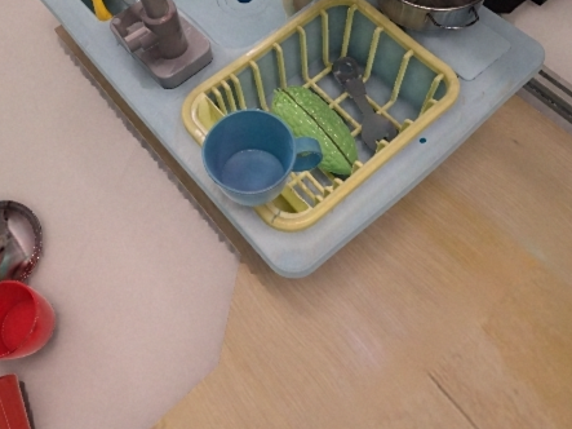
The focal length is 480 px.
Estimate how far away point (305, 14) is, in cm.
39.4
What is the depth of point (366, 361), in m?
0.364
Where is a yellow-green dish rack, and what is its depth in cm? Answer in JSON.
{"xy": [198, 111], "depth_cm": 36.8}
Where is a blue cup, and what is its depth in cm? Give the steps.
Pixel: (264, 169)
Edges: (215, 183), (289, 127)
Span in the image = √((289 - 215)² + (183 - 127)²) = 93 px
True span ≈ 5.9 cm
Depth = focal length · true span / span in the image = 480 · 5.9 / 93 = 30.5 cm
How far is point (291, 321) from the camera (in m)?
0.381
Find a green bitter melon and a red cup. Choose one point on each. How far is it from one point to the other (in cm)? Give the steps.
Green bitter melon: at (332, 128), depth ≈ 37.4 cm
Red cup: at (13, 330), depth ≈ 40.5 cm
Offset in the image plane ≈ 31.4 cm
Depth offset = 40.5 - 37.4 = 3.1 cm
Straight-line distance = √(offset in the image plane² + depth offset²) = √(31.4² + 3.1²) = 31.6 cm
